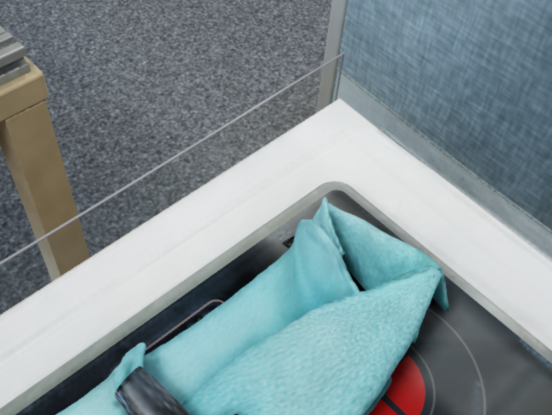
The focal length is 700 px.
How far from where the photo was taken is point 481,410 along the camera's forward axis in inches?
12.58

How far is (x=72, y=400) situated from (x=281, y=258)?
123 millimetres

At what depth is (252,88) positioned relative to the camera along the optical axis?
1231mm

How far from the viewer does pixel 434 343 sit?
1.115 ft

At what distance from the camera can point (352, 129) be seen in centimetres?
43.4

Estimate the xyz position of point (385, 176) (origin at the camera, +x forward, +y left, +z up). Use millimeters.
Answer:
(412, -65, 18)

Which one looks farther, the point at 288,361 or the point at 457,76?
the point at 457,76

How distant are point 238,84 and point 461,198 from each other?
2.870 ft

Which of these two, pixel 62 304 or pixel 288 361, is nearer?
pixel 288 361

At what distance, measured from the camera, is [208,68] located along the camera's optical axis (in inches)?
49.50

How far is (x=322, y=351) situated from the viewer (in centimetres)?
30.9

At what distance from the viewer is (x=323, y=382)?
0.998 ft

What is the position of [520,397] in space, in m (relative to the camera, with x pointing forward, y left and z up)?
(0.325, -0.115, -0.089)

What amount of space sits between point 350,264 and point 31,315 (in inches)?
6.33

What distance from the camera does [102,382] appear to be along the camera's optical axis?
31.1 centimetres

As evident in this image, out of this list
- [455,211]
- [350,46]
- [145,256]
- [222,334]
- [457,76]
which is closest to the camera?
[222,334]

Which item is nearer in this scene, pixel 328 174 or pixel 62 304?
pixel 62 304

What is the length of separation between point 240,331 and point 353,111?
0.176m

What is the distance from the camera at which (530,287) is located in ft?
1.209

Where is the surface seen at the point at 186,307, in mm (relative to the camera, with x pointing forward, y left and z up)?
(345, 45, -50)

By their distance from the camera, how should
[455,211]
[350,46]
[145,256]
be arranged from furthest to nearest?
[350,46]
[455,211]
[145,256]

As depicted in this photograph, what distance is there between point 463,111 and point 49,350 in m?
0.402

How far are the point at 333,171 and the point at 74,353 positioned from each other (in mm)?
179
